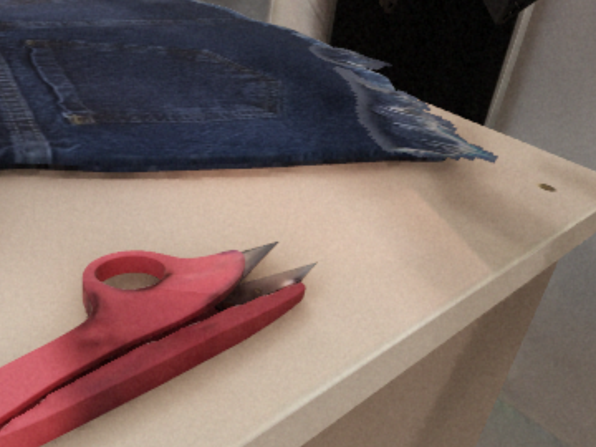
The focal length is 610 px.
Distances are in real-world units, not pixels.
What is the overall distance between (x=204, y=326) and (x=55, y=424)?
4.2 cm

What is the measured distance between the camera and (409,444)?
297 mm

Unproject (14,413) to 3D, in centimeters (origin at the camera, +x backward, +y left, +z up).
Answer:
(-12.4, 5.8, -3.9)

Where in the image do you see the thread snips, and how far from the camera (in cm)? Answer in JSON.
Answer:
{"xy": [81, 389], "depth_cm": 13.1}

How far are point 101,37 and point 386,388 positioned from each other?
27.4 cm

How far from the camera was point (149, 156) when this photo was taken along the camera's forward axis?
0.788 ft

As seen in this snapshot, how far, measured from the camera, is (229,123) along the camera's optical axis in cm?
28.4

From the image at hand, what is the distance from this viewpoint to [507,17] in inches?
12.37

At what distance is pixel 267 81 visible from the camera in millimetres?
350

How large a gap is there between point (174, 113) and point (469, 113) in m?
0.412

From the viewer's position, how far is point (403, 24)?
0.646 metres

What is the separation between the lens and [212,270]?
17.7 centimetres

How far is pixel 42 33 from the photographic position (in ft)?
1.183

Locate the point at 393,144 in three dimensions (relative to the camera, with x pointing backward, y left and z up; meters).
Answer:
(-0.294, -0.046, 0.038)

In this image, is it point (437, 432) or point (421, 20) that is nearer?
point (437, 432)

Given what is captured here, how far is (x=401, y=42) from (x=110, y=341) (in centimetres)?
57.5

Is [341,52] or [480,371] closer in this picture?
[480,371]

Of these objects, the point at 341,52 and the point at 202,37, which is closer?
the point at 202,37
